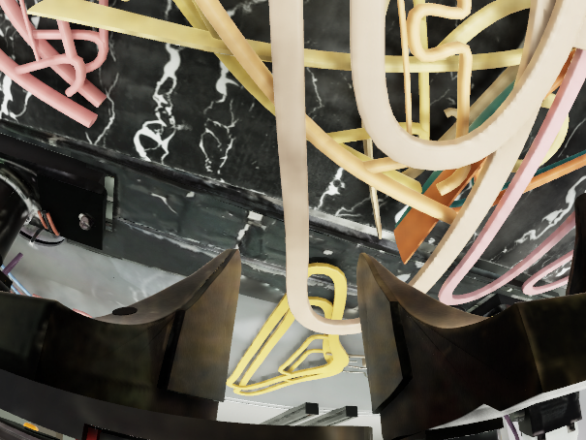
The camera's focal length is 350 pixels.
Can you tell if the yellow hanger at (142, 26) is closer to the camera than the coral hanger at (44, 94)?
Yes.
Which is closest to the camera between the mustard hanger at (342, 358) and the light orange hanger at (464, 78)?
Of the mustard hanger at (342, 358) and the light orange hanger at (464, 78), the lower depth value goes to the light orange hanger.
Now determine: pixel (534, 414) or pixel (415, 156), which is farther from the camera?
Of the two, pixel (534, 414) and pixel (415, 156), the farther is pixel (534, 414).
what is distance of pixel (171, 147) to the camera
Pixel (171, 147) sits 0.229m from the camera.
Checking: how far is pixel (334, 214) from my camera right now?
By my estimate, pixel (334, 214) is 0.272m from the camera.
